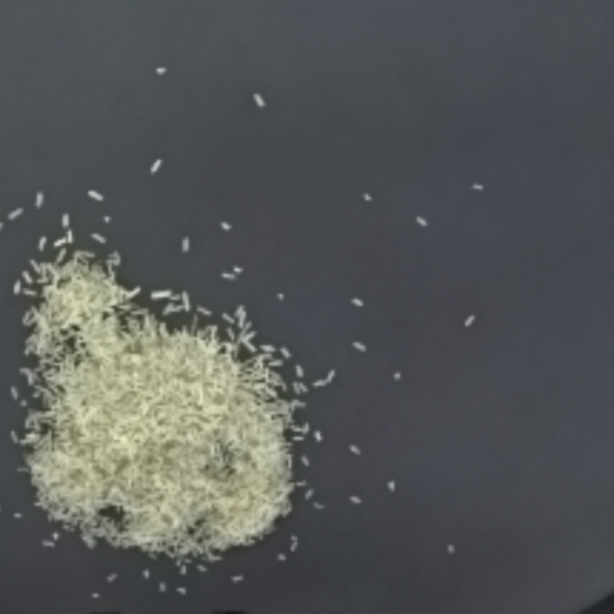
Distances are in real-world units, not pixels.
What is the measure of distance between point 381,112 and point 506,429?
197 millimetres

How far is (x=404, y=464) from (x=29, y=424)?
19.9 cm

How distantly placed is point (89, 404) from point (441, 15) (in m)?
0.249

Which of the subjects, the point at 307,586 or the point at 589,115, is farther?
the point at 307,586

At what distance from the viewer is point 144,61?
0.199 meters

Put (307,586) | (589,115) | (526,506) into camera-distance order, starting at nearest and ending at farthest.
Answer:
(589,115) → (307,586) → (526,506)

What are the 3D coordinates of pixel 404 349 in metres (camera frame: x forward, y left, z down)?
(0.271, -0.050, 0.022)

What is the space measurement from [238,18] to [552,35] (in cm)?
17.9

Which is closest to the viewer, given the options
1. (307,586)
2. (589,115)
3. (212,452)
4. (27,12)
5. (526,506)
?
(27,12)

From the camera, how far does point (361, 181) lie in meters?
0.242

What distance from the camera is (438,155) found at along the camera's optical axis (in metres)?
0.251

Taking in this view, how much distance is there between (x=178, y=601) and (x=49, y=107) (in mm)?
275

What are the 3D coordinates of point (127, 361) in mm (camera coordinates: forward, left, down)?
(225, 78, 24)

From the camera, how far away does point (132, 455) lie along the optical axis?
23.0 cm

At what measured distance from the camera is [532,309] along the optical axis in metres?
0.292

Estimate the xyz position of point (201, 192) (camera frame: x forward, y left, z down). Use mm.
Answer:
(221, 44, -49)

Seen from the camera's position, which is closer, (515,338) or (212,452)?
(212,452)

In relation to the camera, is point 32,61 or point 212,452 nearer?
point 32,61

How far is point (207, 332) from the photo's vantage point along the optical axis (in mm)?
238

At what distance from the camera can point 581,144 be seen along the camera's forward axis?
0.278m

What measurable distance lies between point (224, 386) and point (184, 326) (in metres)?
0.033

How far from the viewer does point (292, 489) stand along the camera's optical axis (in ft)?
0.902

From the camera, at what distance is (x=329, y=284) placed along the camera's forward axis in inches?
9.83
